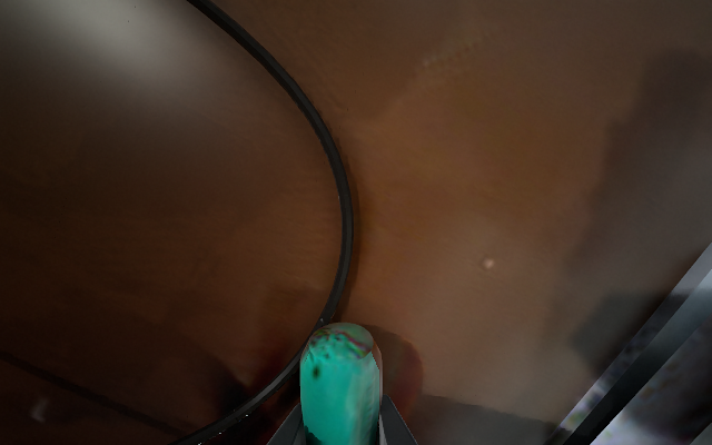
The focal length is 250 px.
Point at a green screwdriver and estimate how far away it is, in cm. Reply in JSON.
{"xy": [327, 373], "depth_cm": 5.6}
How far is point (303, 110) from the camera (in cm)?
6.2
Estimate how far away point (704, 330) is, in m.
0.061
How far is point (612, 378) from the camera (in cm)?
7.5
